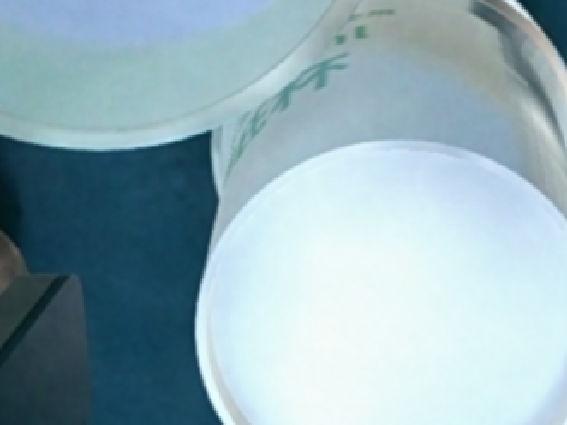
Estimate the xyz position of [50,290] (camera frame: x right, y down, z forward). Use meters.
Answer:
(-0.028, 0.009, 0.141)

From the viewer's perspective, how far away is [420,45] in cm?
17.3

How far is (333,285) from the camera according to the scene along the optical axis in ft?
0.470

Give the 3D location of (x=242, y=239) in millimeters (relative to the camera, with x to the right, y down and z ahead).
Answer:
(-5, 3, 142)

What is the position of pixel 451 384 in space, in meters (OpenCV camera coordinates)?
(0.022, 0.022, 0.146)

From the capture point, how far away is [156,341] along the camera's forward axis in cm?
27.1

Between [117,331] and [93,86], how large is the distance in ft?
0.375

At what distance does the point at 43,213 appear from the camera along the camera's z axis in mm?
263

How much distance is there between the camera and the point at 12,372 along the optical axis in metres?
0.125

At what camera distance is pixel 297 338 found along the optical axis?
0.146 m

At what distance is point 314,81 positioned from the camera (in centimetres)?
16.6

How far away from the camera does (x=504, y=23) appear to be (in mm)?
205

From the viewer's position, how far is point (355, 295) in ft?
0.470
